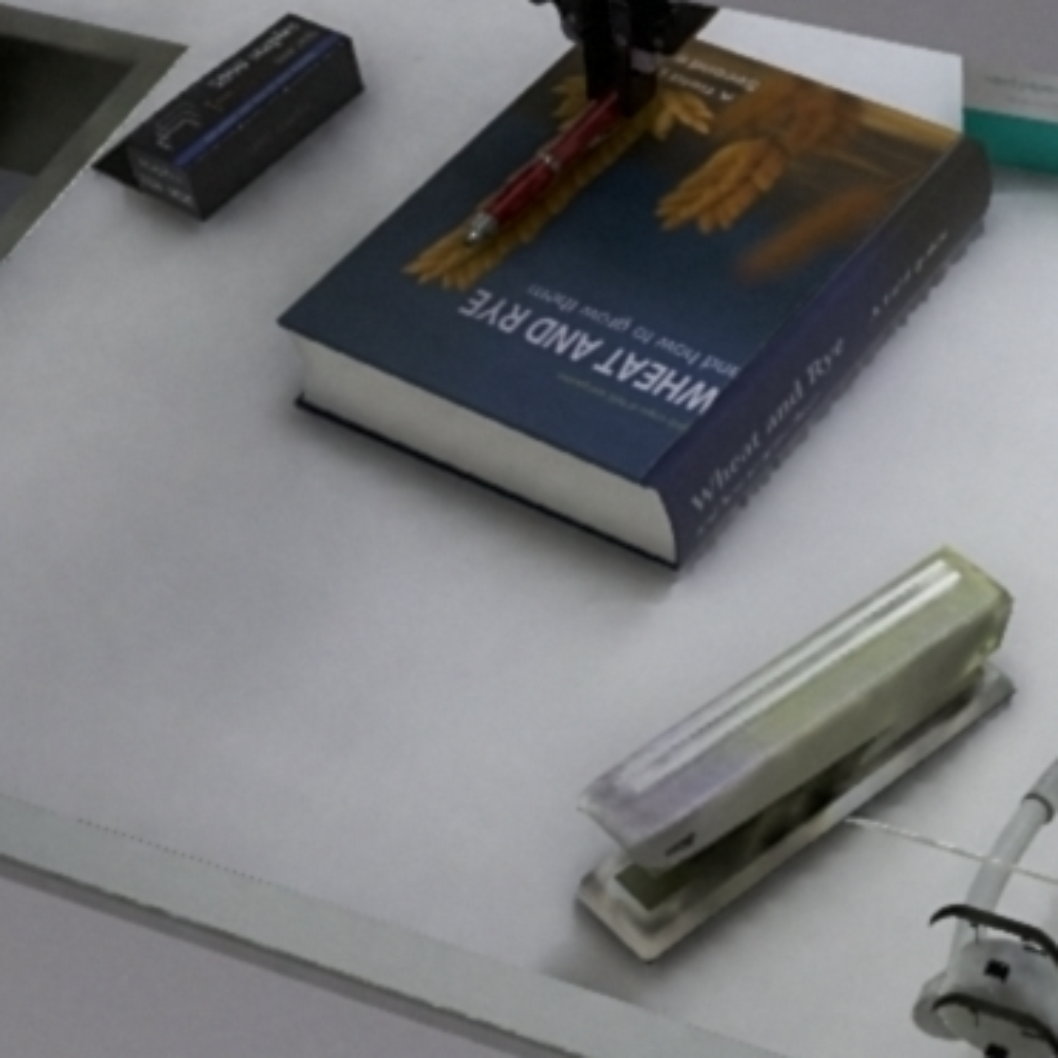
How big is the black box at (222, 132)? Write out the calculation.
True size ≈ 11.8 cm
Edge pixels: (145, 195), (346, 34)
Apparent size = √((346 − 145)² + (195 − 34)²) = 258 px
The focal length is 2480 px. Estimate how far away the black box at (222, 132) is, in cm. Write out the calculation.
Depth = focal length × true size / apparent size = 2480 × 11.8 / 258 = 113.4 cm
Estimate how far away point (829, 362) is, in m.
0.990
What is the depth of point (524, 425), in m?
0.948
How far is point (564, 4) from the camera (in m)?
1.015
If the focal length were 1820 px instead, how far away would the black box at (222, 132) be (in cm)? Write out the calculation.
Depth = focal length × true size / apparent size = 1820 × 11.8 / 258 = 83.2 cm
